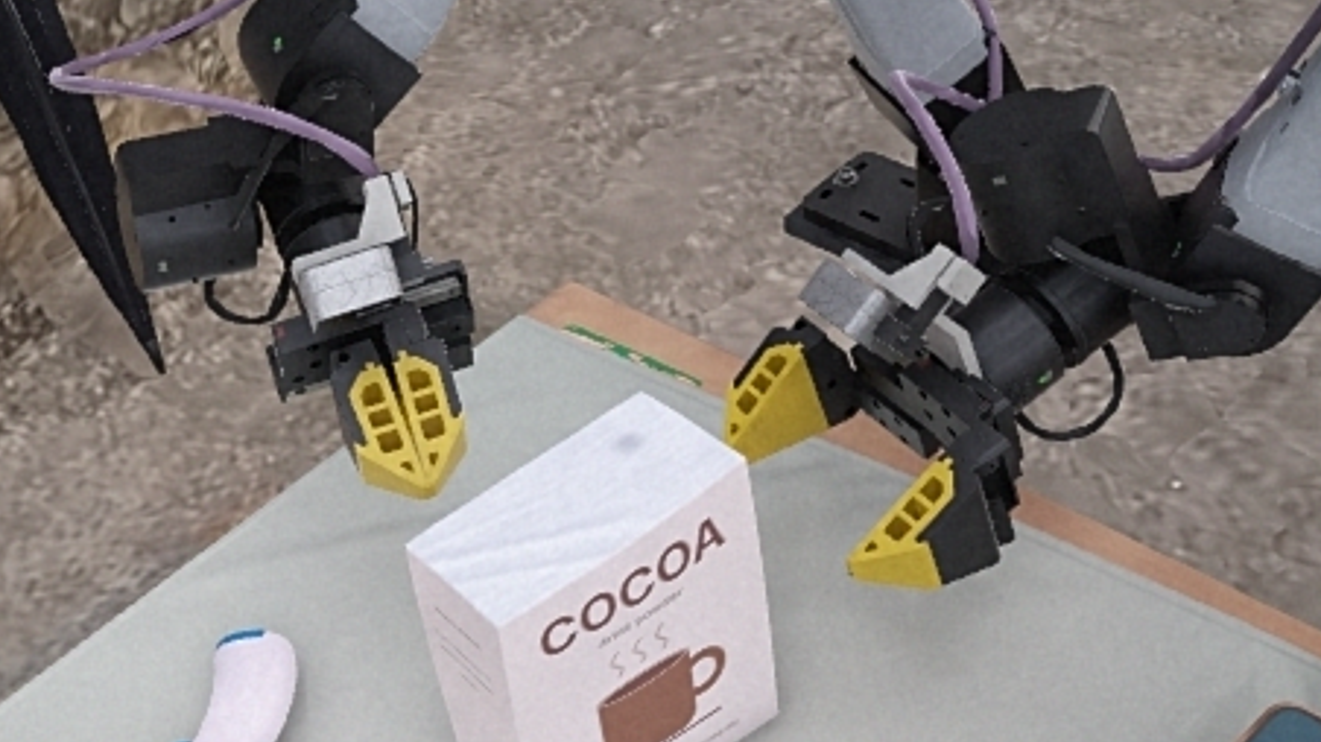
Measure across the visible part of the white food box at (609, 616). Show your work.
True size ≈ 16.9 cm
Edge pixels: (450, 719), (756, 522)
Size in pixels = √((756 - 450)² + (719 - 522)²) = 364 px
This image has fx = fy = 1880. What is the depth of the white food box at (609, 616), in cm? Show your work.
Depth = focal length · true size / size in pixels = 1880 · 16.9 / 364 = 87.3 cm
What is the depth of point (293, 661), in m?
0.968
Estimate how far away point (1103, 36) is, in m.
2.089
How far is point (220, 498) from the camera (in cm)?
173.3
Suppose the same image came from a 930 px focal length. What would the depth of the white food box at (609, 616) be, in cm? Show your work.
Depth = focal length · true size / size in pixels = 930 · 16.9 / 364 = 43.2 cm
